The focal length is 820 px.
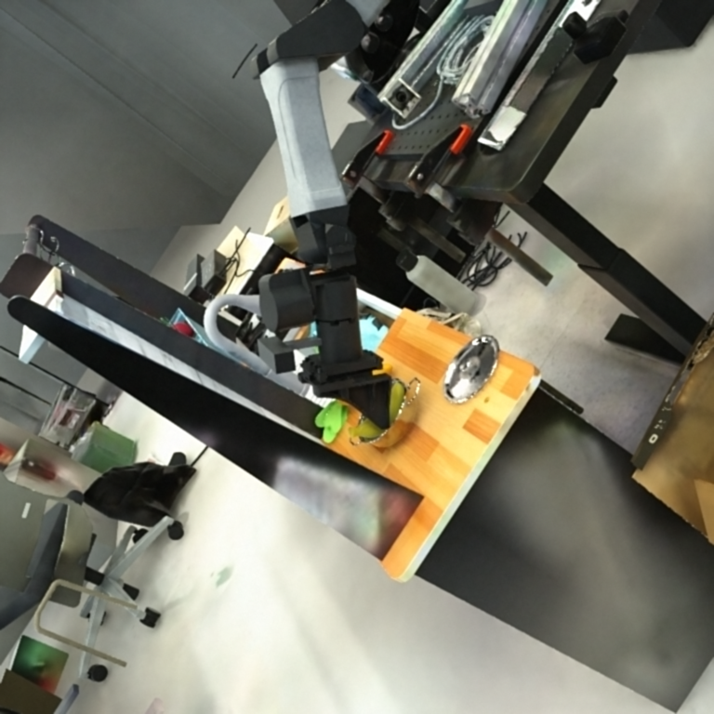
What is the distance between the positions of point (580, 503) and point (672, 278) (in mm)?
822

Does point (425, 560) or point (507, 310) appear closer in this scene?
point (425, 560)

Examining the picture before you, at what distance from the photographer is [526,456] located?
1.01m

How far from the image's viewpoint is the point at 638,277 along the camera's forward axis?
1297mm

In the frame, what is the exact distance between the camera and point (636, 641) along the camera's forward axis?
3.747 feet

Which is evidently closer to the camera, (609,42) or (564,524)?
(609,42)

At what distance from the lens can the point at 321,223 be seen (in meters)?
1.00

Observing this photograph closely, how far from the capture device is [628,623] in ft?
3.71

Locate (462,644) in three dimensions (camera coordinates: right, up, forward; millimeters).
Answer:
(211, -575, 1634)

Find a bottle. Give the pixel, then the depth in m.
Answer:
[462,301], 2.262 m

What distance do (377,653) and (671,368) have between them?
89.0 centimetres

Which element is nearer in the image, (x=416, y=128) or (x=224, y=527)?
(x=416, y=128)

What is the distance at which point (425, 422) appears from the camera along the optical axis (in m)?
1.06

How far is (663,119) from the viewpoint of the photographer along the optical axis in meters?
2.02

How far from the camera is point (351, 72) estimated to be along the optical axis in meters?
1.27

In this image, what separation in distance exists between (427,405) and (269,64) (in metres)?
0.48

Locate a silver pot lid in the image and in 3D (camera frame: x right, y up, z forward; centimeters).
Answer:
(475, 353), at (15.1, 0.4, 104.1)

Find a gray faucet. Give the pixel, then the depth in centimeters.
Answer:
[246,357], 138.1 centimeters

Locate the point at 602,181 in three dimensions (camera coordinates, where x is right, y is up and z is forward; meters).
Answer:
(0.630, 0.449, 2.092)

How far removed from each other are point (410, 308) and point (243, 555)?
3.180 ft
